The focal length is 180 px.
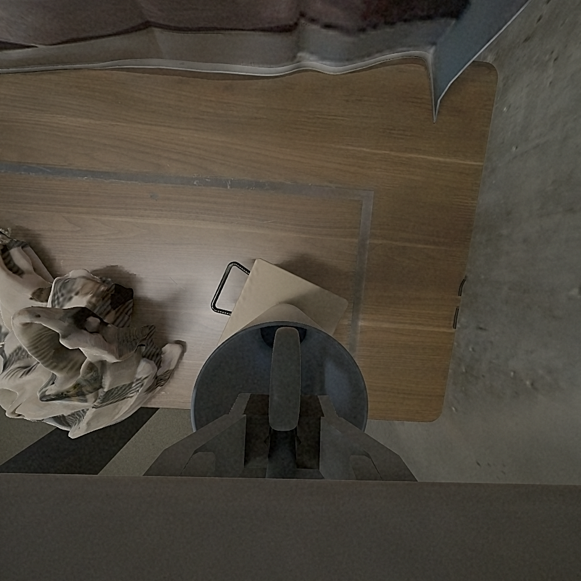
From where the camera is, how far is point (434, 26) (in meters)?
0.279

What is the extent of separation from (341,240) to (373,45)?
1.042ft

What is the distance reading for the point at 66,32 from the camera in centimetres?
26.1

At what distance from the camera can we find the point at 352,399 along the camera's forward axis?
10.4 cm

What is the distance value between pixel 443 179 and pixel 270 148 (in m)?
0.352

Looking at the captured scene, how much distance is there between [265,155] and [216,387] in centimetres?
39.7

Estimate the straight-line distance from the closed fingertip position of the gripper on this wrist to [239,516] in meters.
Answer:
0.060

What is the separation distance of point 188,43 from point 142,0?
5.7 cm

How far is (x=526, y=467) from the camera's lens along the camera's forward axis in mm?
272

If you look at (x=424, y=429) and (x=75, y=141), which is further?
(x=424, y=429)

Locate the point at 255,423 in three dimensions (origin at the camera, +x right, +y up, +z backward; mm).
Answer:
(-12, -47, -62)

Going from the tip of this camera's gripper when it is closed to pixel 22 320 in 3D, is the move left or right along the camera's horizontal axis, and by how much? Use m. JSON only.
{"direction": "left", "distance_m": 0.276}

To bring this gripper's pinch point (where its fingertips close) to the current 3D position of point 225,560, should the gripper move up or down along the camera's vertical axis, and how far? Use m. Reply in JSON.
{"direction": "up", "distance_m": 0.022}

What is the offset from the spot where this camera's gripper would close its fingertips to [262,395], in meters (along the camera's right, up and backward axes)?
(-0.009, 0.009, 0.005)

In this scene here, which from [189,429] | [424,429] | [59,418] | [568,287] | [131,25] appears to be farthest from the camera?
[189,429]

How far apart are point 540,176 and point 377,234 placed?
0.241m

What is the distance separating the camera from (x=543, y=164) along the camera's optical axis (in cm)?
27.6

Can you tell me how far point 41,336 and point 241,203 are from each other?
333 mm

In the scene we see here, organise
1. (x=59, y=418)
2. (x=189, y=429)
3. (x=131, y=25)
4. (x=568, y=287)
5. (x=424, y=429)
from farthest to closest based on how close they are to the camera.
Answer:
1. (x=189, y=429)
2. (x=424, y=429)
3. (x=59, y=418)
4. (x=131, y=25)
5. (x=568, y=287)

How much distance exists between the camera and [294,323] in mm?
87

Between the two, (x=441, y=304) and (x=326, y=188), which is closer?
(x=326, y=188)

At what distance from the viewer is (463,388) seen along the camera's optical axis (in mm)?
369

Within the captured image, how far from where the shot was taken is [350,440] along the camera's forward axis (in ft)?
0.168

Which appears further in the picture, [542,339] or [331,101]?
[331,101]

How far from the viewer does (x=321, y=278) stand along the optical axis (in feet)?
1.209

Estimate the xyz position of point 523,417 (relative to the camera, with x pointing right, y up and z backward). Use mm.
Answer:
(367, -200, -279)

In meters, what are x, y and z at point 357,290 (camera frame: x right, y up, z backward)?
(0.140, 0.001, -0.373)
